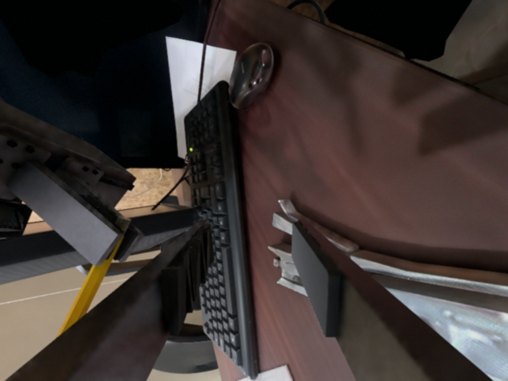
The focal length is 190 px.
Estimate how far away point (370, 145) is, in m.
0.14
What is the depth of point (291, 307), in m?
0.22
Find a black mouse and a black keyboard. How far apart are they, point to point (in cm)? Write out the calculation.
Black mouse: pixel (253, 77), depth ≈ 21.7 cm
Black keyboard: pixel (208, 176), depth ≈ 34.2 cm
Gap across the image ≈ 13.1 cm
Depth gap = 34.2 − 21.7 = 12.5 cm
Distance = √(gap across the image² + depth gap²) = √(13.1² + 12.5²) = 18.1 cm
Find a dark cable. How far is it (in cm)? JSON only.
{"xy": [214, 9], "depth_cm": 31.6}
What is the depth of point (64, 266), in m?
0.25
